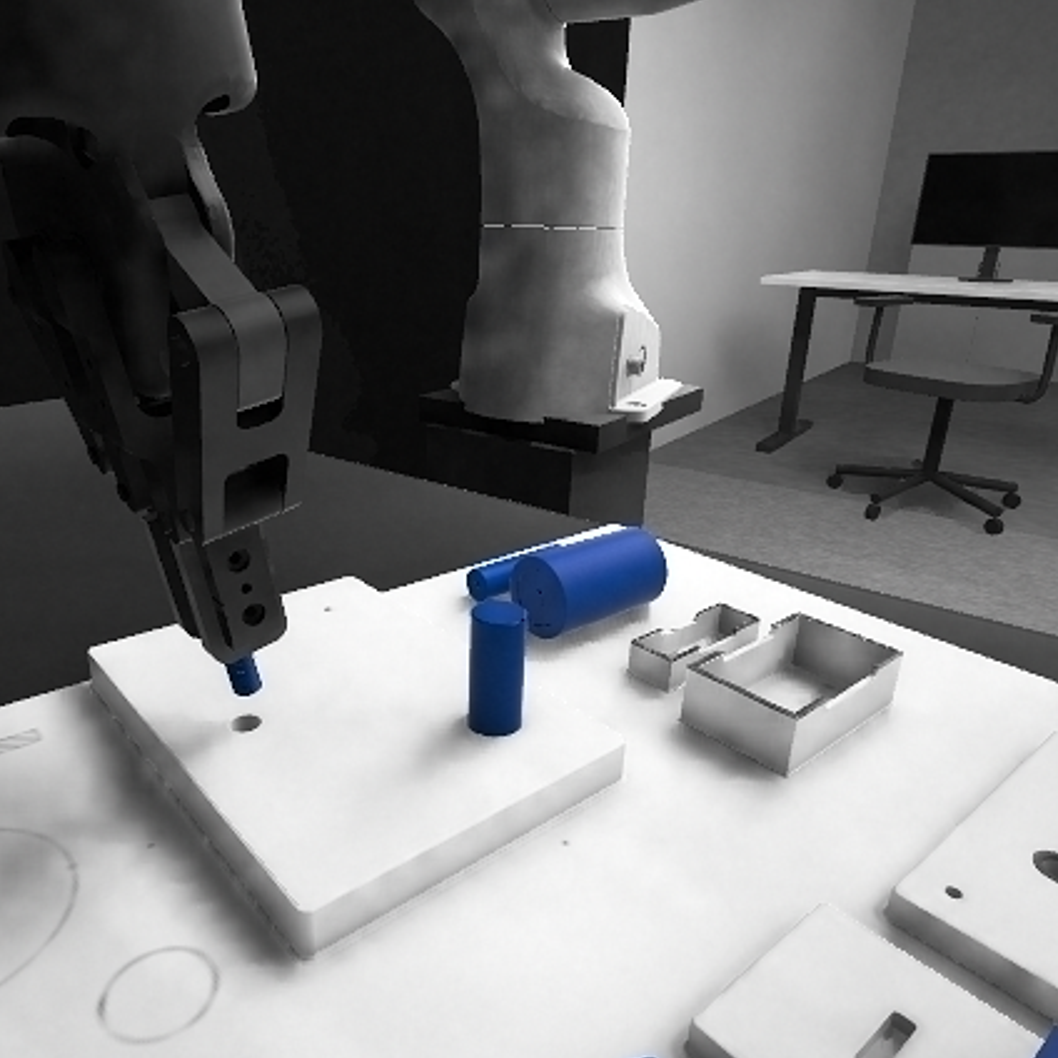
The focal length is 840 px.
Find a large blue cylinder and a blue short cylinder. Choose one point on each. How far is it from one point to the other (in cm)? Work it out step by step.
Large blue cylinder: at (622, 572), depth ≈ 32.8 cm
Blue short cylinder: at (495, 709), depth ≈ 23.8 cm
Difference across the image ≈ 6.4 cm
Depth difference = 32.8 - 23.8 = 9.0 cm
Total distance = √(difference across the image² + depth difference²) = √(6.4² + 9.0²) = 11.0 cm
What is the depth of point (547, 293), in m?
0.62
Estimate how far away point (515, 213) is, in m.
0.61
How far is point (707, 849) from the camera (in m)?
0.22
